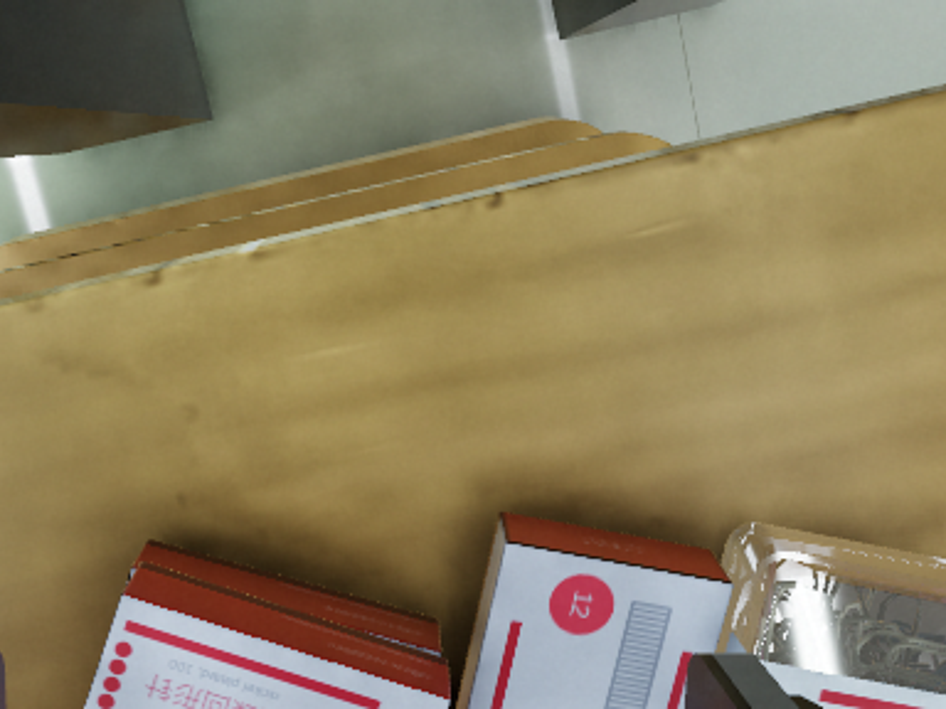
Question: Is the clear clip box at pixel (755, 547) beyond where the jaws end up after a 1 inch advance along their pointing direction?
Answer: Yes.

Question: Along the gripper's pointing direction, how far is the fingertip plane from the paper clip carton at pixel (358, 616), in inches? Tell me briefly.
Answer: Around 2.3 inches forward.

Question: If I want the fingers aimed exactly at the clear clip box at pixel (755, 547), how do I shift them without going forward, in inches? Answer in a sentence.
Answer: Move 2.6 inches to the right and 0.1 inches up.

